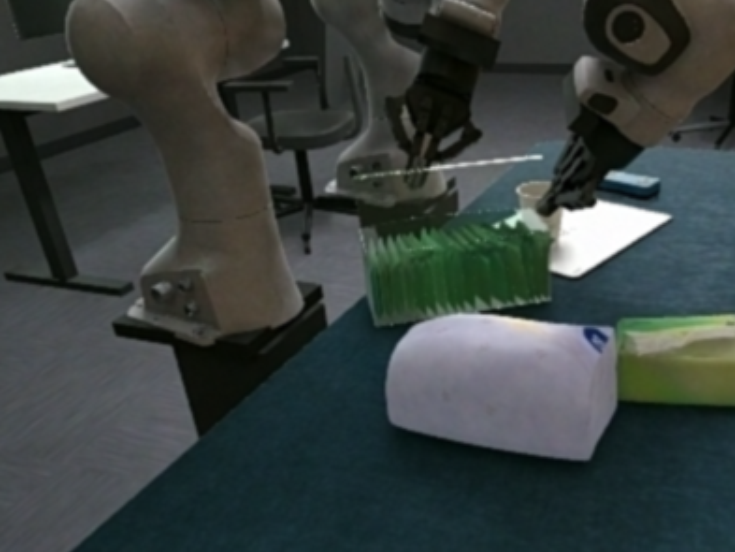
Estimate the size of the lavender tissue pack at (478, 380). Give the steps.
Actual span: about 22.2 cm
Edges: (387, 371), (617, 396)
Span in pixels = sqrt((617 - 387)^2 + (396 - 371)^2) = 231 px
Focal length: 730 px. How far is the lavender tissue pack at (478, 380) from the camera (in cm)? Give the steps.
Distance from the camera = focal length * actual span / span in pixels = 730 * 22.2 / 231 = 70.2 cm
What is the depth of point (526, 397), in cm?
63.7
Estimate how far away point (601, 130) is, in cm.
84.5
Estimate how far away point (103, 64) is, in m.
0.682
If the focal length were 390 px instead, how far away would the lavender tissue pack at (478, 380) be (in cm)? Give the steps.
Distance from the camera = focal length * actual span / span in pixels = 390 * 22.2 / 231 = 37.5 cm
